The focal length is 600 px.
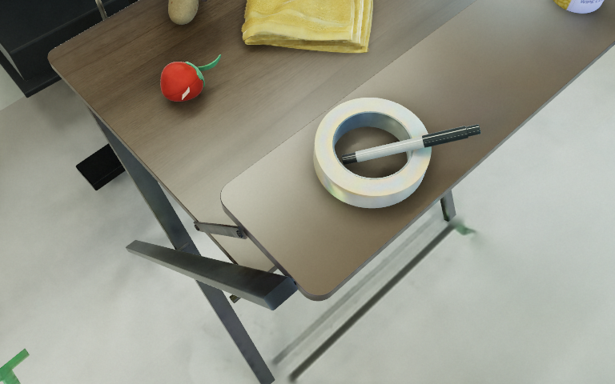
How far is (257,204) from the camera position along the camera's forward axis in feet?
1.87

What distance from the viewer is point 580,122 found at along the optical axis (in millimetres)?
1658

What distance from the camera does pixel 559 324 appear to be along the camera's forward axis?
1.38 m

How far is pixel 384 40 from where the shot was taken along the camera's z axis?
0.85 meters

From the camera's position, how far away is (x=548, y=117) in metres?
1.67

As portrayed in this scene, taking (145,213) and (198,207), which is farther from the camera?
(145,213)

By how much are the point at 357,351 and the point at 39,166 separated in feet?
3.08

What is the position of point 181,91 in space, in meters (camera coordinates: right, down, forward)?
(-0.158, -0.126, 0.755)

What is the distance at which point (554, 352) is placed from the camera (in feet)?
4.42

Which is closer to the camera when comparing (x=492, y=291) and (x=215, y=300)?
(x=215, y=300)

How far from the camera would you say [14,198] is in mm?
1519

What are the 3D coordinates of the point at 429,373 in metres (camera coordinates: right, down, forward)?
(0.268, 0.397, 1.320)

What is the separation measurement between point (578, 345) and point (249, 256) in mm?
991

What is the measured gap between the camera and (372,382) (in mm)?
1309

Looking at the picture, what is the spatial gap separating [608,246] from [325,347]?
0.74m

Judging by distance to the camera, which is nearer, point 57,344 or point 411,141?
point 411,141

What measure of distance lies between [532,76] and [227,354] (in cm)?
93.5
